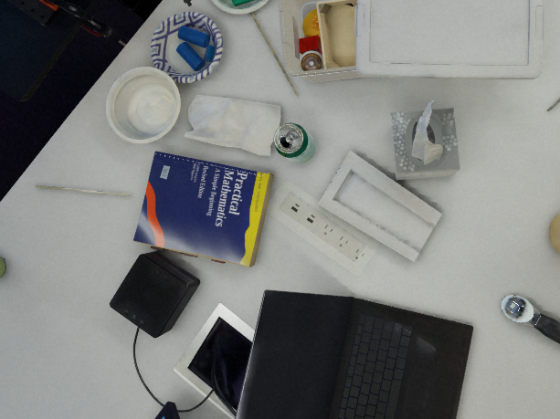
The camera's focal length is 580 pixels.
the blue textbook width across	244 mm.
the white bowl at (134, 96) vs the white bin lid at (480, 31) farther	The white bowl.
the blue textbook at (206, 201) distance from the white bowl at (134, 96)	282 mm.
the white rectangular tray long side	215 mm.
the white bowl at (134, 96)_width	154 mm.
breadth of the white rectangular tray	114 mm.
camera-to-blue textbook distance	1134 mm.
